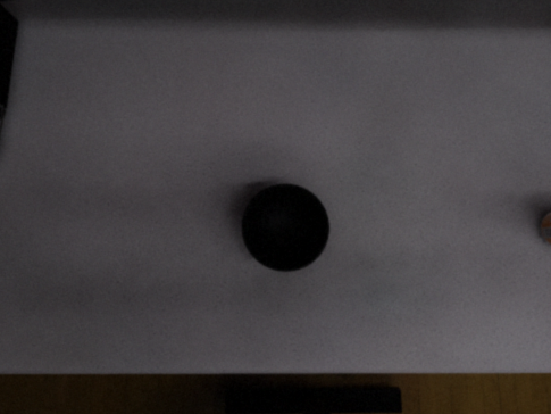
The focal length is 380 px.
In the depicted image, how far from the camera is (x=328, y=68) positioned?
24.79 inches

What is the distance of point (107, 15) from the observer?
2.098 ft

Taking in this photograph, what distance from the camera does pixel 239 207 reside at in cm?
59.0

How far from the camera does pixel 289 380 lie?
4.494 feet

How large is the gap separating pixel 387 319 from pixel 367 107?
33.7cm

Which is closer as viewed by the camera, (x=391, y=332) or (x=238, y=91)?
(x=391, y=332)

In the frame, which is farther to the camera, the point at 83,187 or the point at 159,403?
the point at 159,403

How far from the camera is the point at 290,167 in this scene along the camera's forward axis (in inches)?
23.69

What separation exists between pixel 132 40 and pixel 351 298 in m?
0.555

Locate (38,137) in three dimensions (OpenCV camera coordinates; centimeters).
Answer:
(-38.1, -11.3, 60.4)

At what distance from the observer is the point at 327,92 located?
62.3cm

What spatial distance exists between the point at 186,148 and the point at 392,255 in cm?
36.5

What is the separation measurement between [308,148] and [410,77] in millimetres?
214

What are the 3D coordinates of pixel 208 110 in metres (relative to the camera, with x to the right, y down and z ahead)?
(-0.110, -0.158, 0.615)

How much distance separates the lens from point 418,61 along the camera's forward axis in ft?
2.080

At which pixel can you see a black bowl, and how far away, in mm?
(283, 224), 579 mm

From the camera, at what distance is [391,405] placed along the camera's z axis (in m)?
1.293

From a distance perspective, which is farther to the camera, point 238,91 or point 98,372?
point 238,91
